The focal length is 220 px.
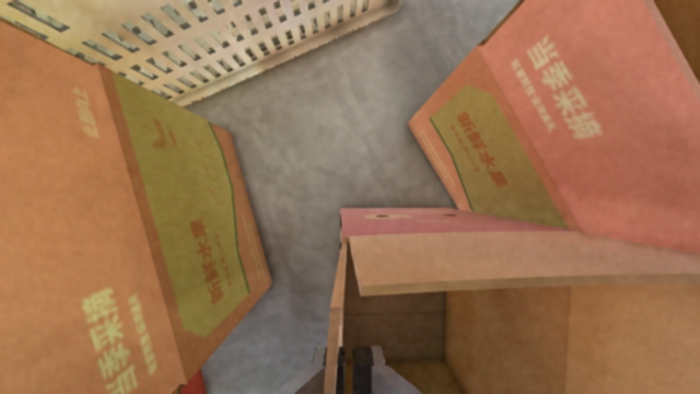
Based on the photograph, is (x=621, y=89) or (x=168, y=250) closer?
(x=621, y=89)

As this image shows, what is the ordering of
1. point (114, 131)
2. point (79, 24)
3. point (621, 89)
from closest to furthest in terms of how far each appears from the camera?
point (621, 89) → point (114, 131) → point (79, 24)

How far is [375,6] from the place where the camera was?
33.5cm

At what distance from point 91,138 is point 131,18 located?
0.473 feet

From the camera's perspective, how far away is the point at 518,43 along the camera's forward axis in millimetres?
141

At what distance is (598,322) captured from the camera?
15.0cm

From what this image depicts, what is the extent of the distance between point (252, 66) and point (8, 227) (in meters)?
0.320

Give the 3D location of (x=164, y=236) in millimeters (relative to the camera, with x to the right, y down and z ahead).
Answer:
(-158, 34, 189)

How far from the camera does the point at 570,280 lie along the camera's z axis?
0.255ft

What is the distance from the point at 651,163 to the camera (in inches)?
4.47

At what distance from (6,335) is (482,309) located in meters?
0.366

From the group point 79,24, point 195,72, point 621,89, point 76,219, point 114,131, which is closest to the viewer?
point 621,89

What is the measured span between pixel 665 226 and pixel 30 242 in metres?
0.336

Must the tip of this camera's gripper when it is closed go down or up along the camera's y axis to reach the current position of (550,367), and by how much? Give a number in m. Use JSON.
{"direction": "down", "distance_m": 0.057}

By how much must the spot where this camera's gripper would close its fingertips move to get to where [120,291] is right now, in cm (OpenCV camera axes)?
(-15.0, -2.2, 3.1)

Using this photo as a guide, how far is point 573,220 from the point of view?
0.177 m

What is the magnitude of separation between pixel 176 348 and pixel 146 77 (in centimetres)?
31.5

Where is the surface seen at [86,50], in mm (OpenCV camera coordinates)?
(-262, -145, 221)

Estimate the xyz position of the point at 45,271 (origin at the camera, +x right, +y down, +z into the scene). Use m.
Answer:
(-0.157, 0.039, 0.115)

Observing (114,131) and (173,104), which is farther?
(173,104)

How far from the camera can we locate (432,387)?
0.316 meters

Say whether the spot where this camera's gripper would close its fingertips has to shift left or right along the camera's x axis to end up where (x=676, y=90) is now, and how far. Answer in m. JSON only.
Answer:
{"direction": "right", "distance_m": 0.138}

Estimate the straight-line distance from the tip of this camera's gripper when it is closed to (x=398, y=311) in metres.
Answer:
0.278

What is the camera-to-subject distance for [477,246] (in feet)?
0.391

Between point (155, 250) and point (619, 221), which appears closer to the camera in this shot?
point (619, 221)

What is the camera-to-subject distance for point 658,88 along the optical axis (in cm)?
9.7

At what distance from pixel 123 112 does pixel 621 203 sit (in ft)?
1.189
